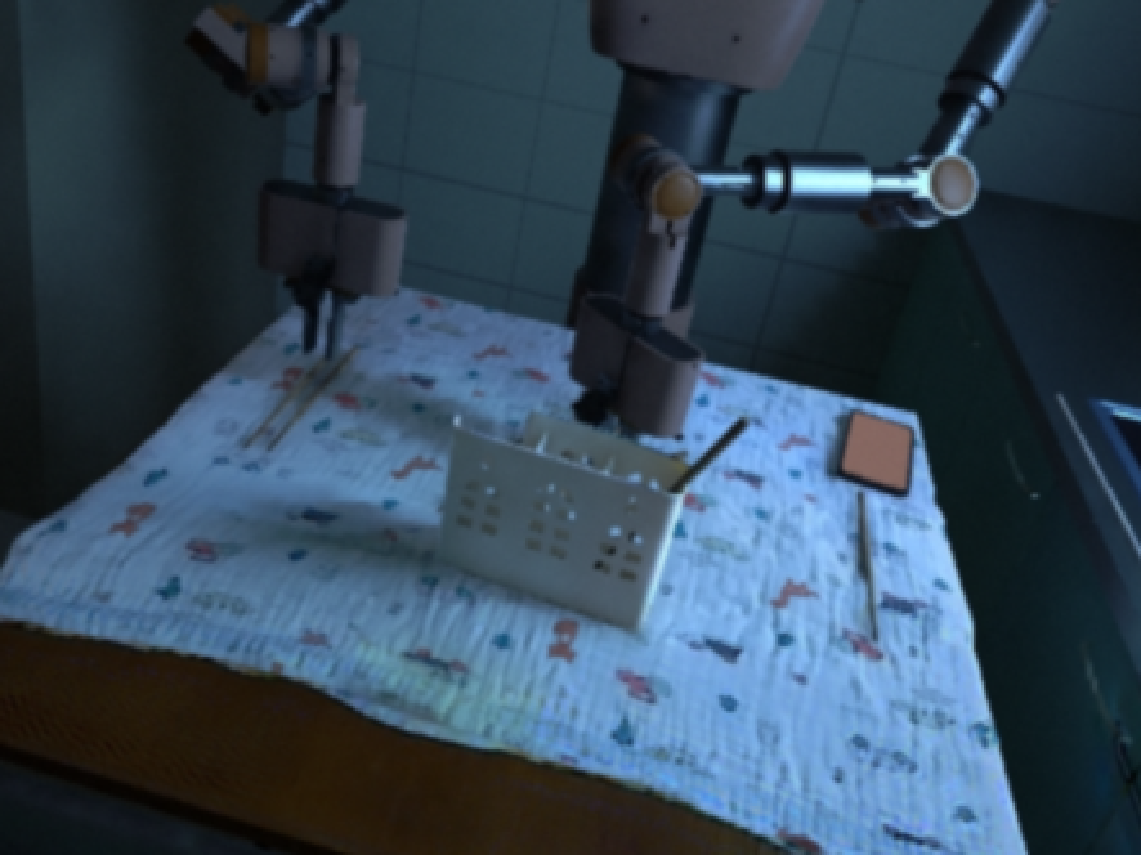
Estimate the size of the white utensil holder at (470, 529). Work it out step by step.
Physical span ≈ 19.1 cm
Opposite edges: (445, 473), (666, 547)
Span in pixels = √((666 - 445)² + (547 - 473)²) = 233 px
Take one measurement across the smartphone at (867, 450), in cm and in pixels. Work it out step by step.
Physical span ≈ 7.9 cm
Opposite edges: (842, 443), (911, 464)
Span in pixels = √((911 - 842)² + (464 - 443)²) = 72 px
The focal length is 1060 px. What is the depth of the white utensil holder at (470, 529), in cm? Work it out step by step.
Distance from the camera = focal length × physical span / span in pixels = 1060 × 19.1 / 233 = 86.9 cm
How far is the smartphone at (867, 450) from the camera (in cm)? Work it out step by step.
Distance from the camera = focal length × physical span / span in pixels = 1060 × 7.9 / 72 = 116.3 cm
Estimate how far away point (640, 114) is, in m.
1.359
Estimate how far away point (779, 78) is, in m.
1.293
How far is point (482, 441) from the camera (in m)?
0.860
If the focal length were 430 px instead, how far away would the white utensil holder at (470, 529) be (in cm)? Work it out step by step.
Distance from the camera = focal length × physical span / span in pixels = 430 × 19.1 / 233 = 35.2 cm
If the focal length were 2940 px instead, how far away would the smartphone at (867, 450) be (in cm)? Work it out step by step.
Distance from the camera = focal length × physical span / span in pixels = 2940 × 7.9 / 72 = 322.6 cm
